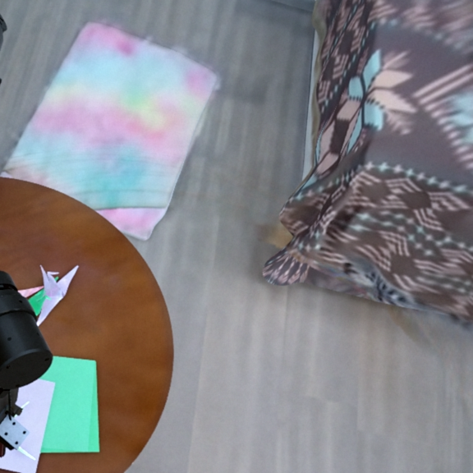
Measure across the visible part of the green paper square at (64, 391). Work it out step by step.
True size: about 14.4 cm
Edge pixels: (60, 449), (67, 358)
Size in pixels = sqrt((67 - 60)^2 + (449 - 358)^2) = 91 px
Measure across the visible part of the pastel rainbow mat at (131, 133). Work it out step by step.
True size: about 40.0 cm
Edge pixels: (45, 94), (185, 158)
Size in pixels = sqrt((185 - 45)^2 + (158 - 94)^2) = 154 px
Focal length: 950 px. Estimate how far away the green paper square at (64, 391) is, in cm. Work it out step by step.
Depth = focal length * true size / size in pixels = 950 * 14.4 / 91 = 150.3 cm
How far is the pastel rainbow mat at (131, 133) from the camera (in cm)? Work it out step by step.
Depth = focal length * true size / size in pixels = 950 * 40.0 / 154 = 246.8 cm
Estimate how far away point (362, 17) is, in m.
2.249
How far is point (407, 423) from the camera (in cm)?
222.8
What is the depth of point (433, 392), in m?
2.283
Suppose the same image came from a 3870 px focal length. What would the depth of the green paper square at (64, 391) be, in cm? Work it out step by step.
Depth = focal length * true size / size in pixels = 3870 * 14.4 / 91 = 612.4 cm
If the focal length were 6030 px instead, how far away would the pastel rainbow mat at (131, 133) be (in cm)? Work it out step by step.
Depth = focal length * true size / size in pixels = 6030 * 40.0 / 154 = 1566.2 cm
